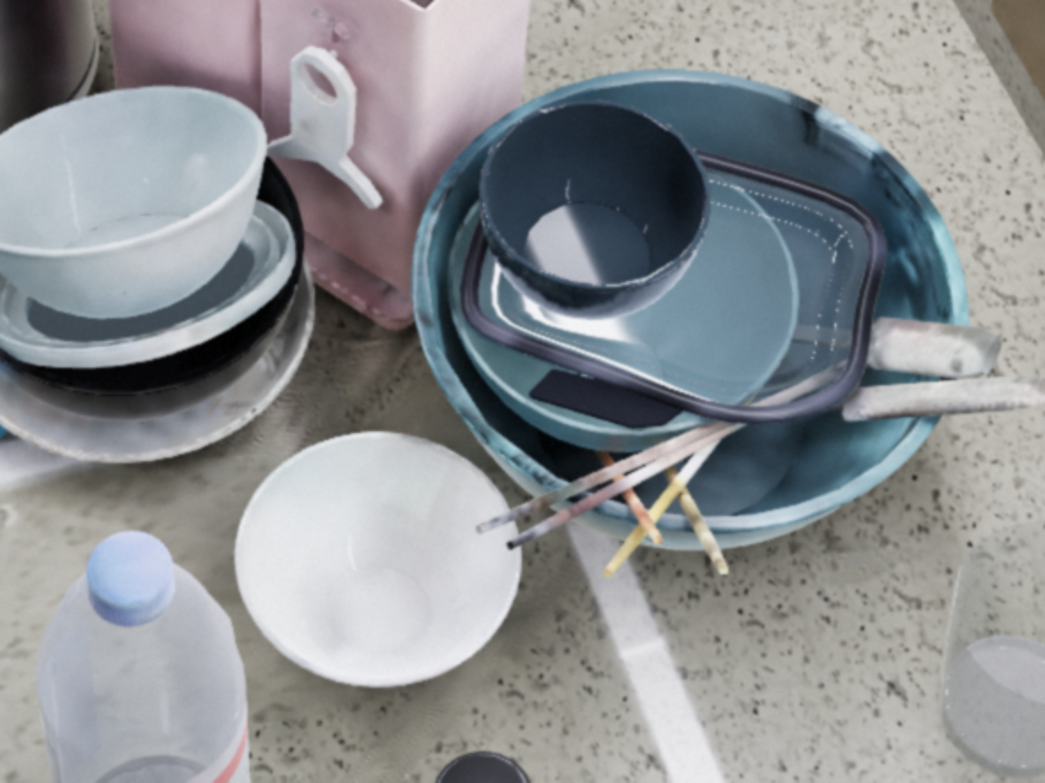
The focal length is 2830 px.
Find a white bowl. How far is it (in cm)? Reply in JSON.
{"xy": [342, 552], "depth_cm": 132.9}
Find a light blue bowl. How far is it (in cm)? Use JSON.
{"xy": [62, 184], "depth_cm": 139.0}
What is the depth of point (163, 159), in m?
1.397
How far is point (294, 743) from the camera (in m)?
1.281
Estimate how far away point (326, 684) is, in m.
1.300
